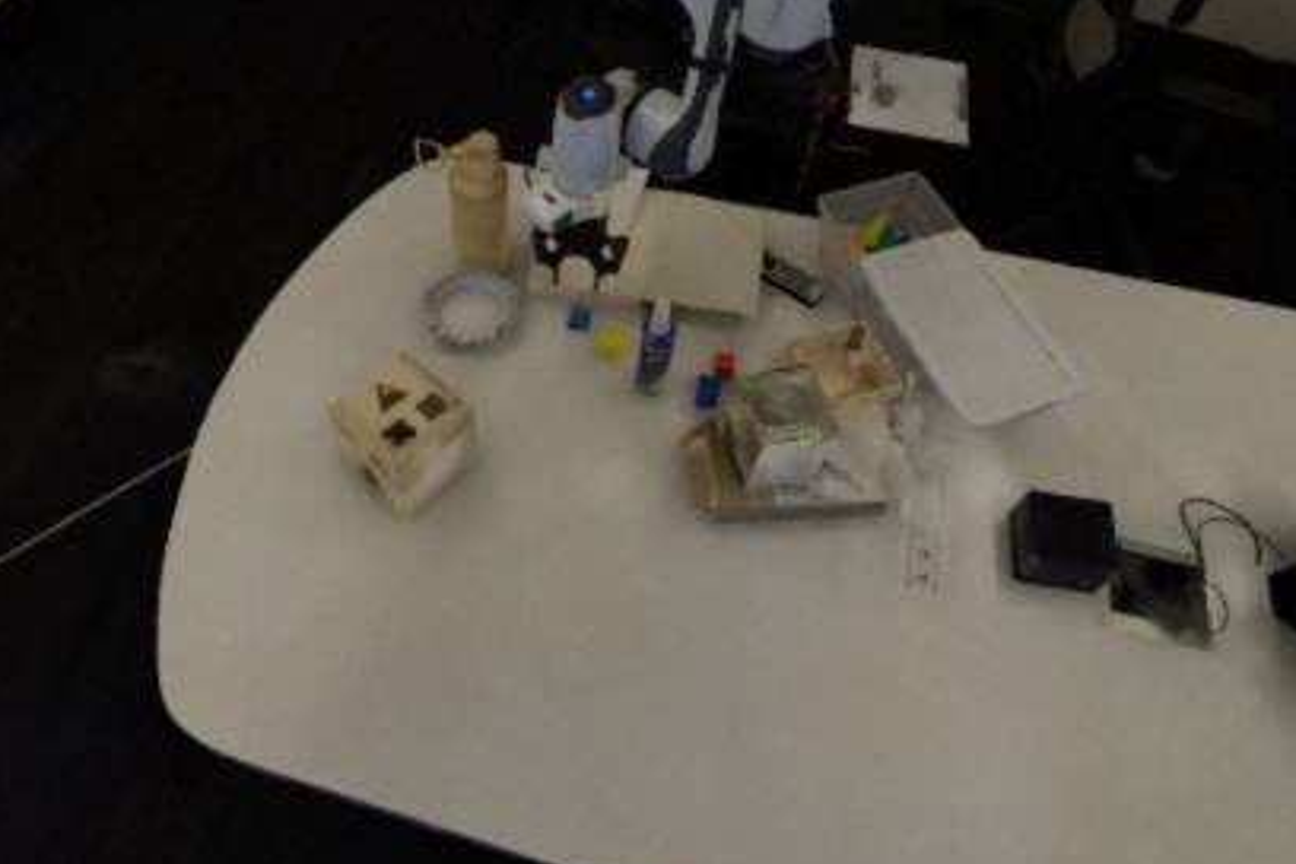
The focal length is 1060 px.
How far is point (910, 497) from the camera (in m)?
1.539
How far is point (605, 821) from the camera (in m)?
1.260
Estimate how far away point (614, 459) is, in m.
1.547
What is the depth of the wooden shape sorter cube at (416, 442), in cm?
147.1
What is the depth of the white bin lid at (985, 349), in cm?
166.2
